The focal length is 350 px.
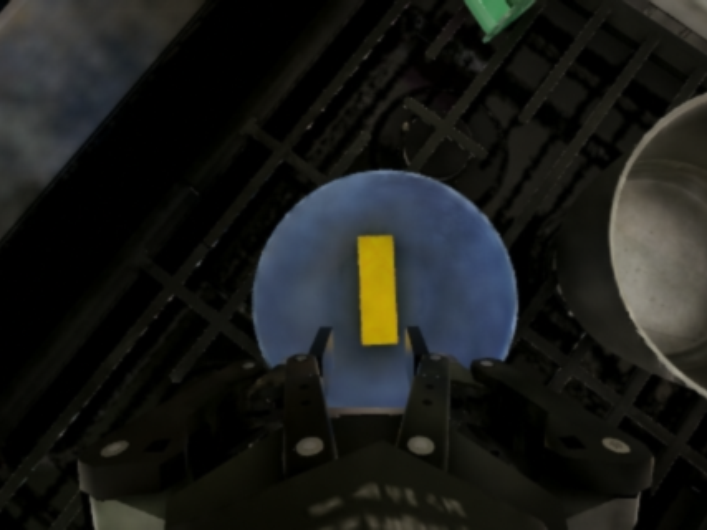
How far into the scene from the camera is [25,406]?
0.301 metres

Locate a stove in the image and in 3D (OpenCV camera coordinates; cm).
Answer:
(125, 272), at (-19.2, 0.6, 30.3)

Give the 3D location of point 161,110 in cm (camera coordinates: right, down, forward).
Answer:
(-14.8, -12.0, 27.7)

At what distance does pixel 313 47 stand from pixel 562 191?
283 mm

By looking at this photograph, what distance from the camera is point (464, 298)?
0.265 m

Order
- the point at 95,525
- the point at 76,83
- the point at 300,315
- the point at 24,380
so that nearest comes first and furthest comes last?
the point at 95,525 < the point at 76,83 < the point at 300,315 < the point at 24,380

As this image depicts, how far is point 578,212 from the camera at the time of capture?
0.234m

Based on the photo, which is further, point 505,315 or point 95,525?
point 505,315

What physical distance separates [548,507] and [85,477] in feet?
0.340

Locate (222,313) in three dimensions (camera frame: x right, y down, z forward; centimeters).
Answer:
(-10.8, 4.1, 29.4)

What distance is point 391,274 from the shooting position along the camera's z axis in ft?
0.844

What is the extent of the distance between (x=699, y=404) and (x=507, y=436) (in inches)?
10.74

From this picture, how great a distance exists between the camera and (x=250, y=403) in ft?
0.413

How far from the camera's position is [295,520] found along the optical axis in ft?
0.138

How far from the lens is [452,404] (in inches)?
4.97

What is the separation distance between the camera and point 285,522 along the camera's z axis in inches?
1.67

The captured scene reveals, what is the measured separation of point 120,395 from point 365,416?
0.350 metres

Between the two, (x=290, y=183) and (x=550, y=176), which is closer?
(x=550, y=176)

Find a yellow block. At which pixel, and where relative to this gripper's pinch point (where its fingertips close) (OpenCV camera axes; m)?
(379, 300), offset (0.011, -0.016, 0.074)
